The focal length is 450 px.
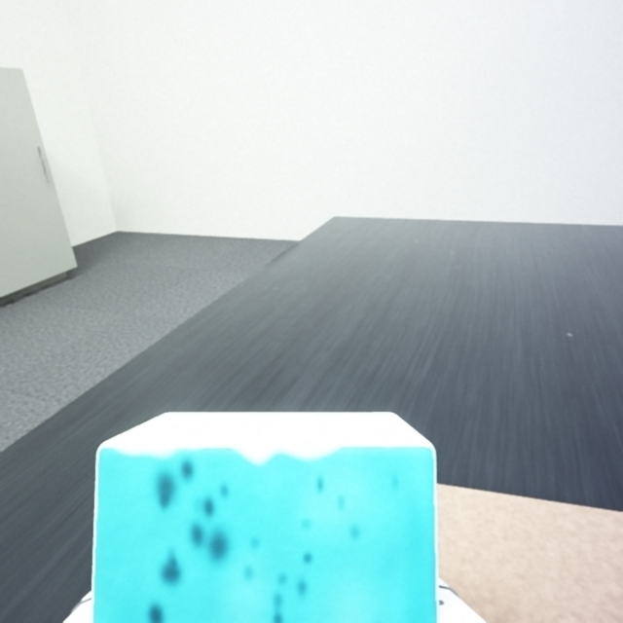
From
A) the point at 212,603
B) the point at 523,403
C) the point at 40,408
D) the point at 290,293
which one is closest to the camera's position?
the point at 212,603

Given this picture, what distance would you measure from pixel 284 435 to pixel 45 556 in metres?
0.23

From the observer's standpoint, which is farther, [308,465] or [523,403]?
[523,403]

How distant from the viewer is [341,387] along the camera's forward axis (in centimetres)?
35.4

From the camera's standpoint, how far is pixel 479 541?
0.539 feet

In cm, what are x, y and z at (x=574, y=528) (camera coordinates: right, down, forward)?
(9.8, 8.0, 16.7)

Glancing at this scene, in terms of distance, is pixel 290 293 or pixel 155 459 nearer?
pixel 155 459

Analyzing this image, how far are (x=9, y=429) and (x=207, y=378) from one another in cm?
94.8

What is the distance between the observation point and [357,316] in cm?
47.1

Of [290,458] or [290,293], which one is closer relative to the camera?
[290,458]

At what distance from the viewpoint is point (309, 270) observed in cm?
61.5

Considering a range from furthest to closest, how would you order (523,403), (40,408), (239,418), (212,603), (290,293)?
(40,408) → (290,293) → (523,403) → (239,418) → (212,603)

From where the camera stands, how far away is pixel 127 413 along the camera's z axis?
0.34m

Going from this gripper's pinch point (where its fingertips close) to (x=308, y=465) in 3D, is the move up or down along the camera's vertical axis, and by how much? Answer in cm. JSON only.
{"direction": "up", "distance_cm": 2.8}

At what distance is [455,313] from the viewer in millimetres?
466

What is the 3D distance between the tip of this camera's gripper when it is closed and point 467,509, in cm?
11.5

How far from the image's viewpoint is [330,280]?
57.3cm

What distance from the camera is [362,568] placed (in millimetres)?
63

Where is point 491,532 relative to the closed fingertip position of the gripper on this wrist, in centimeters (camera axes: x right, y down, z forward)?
(6.7, 3.2, 8.3)

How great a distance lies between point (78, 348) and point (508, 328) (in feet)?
4.43

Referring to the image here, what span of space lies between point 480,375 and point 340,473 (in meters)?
0.33

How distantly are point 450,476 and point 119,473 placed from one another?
9.45 inches

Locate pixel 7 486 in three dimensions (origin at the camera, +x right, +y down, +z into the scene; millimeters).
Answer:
(-185, 106, 275)

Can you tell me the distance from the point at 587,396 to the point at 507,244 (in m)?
0.40

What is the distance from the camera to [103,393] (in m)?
0.36

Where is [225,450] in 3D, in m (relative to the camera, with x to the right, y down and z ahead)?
(-0.012, 0.020, 0.064)

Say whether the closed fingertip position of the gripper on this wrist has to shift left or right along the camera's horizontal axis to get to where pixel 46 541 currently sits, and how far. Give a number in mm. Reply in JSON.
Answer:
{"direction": "left", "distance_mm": 139}
